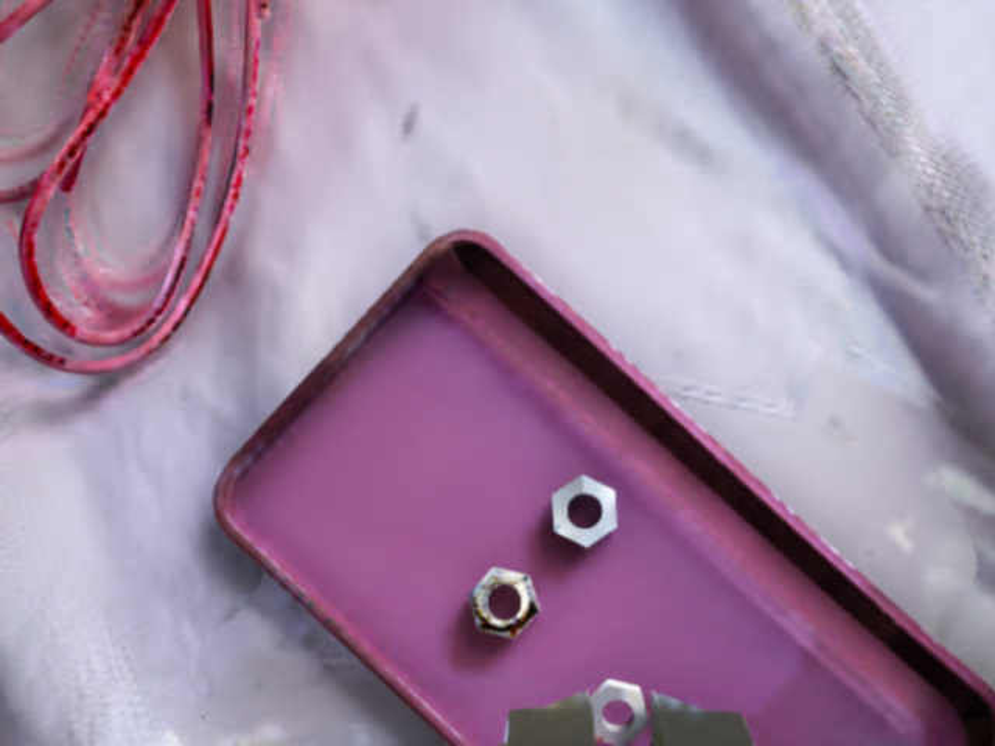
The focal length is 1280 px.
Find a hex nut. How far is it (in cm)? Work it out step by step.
Pixel: (591, 488)
Opposite edges: (555, 530), (613, 491)
Size in pixels = sqrt((613 - 555)^2 + (530 - 491)^2) = 70 px
Real size ≈ 1.4 cm
Depth = focal length * real size / size in pixels = 1280 * 1.4 / 70 = 25.6 cm
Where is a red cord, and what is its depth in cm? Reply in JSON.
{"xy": [98, 111], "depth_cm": 26.5}
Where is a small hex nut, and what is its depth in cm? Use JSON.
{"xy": [635, 695], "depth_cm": 22.4}
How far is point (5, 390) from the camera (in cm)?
27.8
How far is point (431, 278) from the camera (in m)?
0.278
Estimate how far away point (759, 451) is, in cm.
27.5
